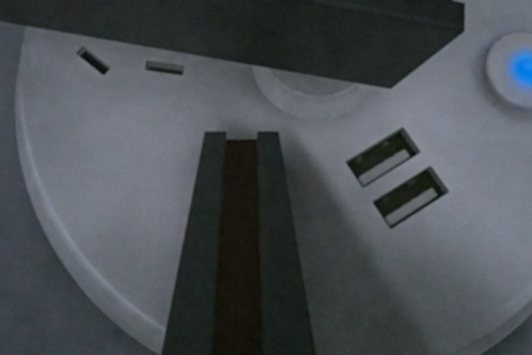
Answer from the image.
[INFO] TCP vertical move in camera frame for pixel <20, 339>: down
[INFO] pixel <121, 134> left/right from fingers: 2 cm to the left
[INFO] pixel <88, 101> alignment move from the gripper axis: 3 cm to the left, 1 cm up
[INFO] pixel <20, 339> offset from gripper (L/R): 5 cm to the left
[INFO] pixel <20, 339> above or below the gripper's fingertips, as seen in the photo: below
